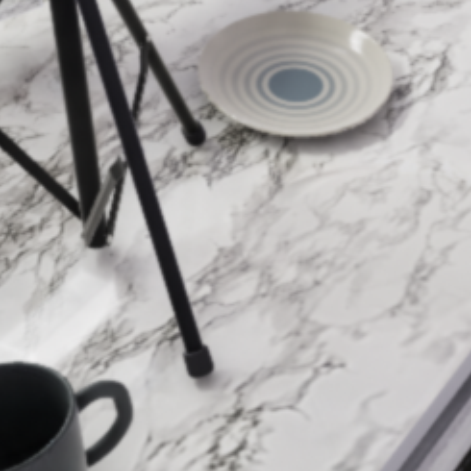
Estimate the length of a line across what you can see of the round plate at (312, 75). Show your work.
True span ≈ 17.9 cm
Edge pixels: (198, 74), (393, 74)
Apparent span = 393 - 198 = 195 px
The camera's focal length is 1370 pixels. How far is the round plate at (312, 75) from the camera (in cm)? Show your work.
Distance = focal length * true span / apparent span = 1370 * 17.9 / 195 = 125.8 cm
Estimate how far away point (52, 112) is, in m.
1.239
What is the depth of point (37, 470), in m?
0.777
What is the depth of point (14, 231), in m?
1.091
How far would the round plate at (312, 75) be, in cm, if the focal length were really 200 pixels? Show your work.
Distance = focal length * true span / apparent span = 200 * 17.9 / 195 = 18.4 cm
